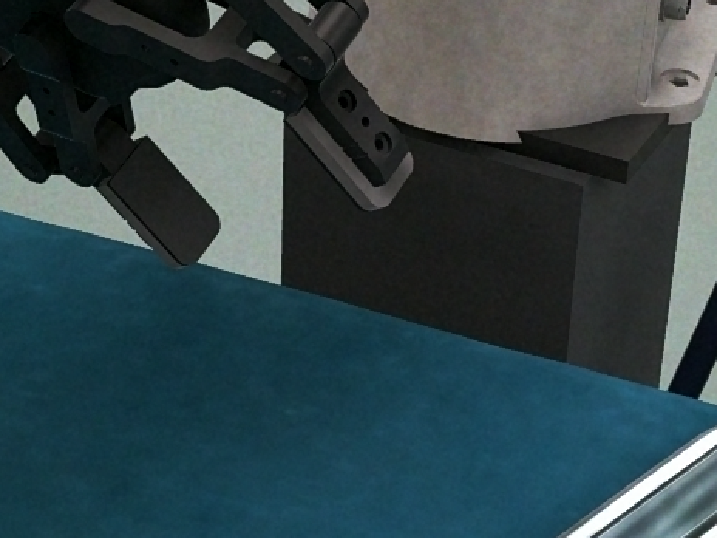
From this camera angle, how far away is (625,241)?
1084mm

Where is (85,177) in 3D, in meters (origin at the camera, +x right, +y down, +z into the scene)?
(-0.081, -0.027, 0.732)

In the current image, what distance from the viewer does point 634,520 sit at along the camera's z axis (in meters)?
0.792

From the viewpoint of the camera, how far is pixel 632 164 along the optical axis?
100.6 centimetres

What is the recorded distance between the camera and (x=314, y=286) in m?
1.098

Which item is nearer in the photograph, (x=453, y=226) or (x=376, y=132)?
(x=376, y=132)

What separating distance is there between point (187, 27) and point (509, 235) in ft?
1.259

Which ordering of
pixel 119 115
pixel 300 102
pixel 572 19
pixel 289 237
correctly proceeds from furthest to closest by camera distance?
pixel 289 237, pixel 572 19, pixel 119 115, pixel 300 102

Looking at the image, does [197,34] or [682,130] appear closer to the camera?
[197,34]

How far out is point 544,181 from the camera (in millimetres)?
1012

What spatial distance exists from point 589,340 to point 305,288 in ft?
0.428

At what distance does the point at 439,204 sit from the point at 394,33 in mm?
76

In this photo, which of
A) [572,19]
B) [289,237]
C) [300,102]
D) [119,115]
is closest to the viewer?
[300,102]

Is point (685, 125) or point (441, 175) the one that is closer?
point (441, 175)

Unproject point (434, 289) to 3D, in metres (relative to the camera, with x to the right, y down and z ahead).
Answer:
(0.033, 0.009, 1.067)

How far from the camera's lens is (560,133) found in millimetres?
1017

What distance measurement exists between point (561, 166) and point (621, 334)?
0.134 metres

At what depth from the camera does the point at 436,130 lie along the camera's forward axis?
102.4 centimetres

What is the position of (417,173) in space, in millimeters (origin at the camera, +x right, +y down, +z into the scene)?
(25, -41, 1041)

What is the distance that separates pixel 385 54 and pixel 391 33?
0.034ft

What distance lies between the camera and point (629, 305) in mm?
1121

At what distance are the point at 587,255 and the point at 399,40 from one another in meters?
0.121

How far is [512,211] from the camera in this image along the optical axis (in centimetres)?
102.7
